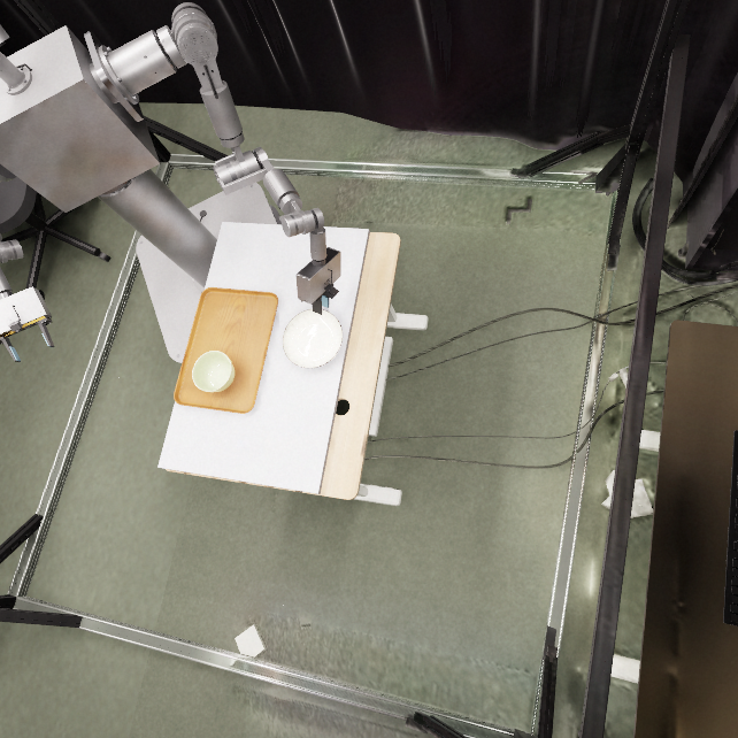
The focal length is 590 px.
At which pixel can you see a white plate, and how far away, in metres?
(318, 341), 1.724 metres

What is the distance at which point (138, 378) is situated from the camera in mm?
2598

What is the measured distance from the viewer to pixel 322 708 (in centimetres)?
205.3

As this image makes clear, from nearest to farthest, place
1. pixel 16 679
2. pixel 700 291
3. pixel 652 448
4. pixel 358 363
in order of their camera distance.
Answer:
pixel 358 363
pixel 652 448
pixel 700 291
pixel 16 679

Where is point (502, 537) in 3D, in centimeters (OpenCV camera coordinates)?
(47.4, 59.4, 207.8)

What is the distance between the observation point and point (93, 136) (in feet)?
4.548

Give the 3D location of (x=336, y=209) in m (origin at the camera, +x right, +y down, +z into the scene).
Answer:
(-0.143, -0.703, 2.620)

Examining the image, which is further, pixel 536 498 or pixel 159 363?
pixel 159 363

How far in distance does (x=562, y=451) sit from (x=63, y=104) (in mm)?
1806

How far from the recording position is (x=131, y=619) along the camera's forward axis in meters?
2.297

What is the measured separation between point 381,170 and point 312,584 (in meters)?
1.716

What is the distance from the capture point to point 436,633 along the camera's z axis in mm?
2038

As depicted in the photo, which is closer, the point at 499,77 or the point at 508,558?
the point at 508,558

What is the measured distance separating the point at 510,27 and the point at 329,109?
1.008 meters

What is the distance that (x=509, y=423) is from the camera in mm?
2185

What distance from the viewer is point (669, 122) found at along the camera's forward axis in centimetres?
159.7

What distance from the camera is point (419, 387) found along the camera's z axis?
7.555ft

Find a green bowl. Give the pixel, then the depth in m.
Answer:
[220,371], 1.762 m

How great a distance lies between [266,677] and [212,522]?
59.9 centimetres
